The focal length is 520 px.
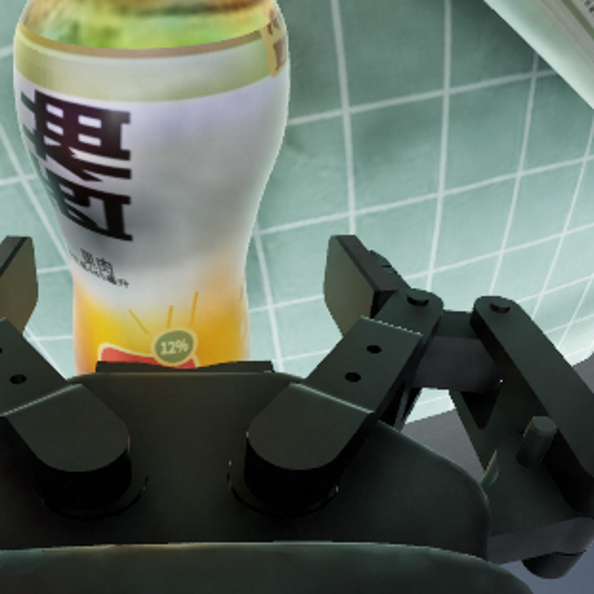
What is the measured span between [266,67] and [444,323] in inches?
2.66

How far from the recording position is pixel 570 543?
2.84 inches

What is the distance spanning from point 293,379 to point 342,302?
0.055 metres

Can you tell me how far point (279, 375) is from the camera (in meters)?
0.089

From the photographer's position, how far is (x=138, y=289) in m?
0.129

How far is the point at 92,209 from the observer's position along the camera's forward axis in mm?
104

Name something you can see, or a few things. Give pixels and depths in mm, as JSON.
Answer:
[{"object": "orange drink bottle", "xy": [163, 232], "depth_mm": 111}]

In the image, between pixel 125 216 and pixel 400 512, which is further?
pixel 125 216

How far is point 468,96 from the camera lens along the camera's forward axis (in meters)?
0.173

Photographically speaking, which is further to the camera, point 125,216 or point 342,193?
point 342,193

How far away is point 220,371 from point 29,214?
0.128m

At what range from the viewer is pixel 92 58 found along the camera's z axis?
80mm

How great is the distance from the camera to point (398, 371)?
0.268 feet

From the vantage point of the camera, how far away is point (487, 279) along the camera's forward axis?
26.0cm

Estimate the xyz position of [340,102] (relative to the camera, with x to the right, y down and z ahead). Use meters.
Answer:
(0.016, -0.064, 0.164)

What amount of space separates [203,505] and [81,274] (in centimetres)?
9.3

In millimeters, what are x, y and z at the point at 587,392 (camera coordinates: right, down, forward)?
(53, 20, 85)
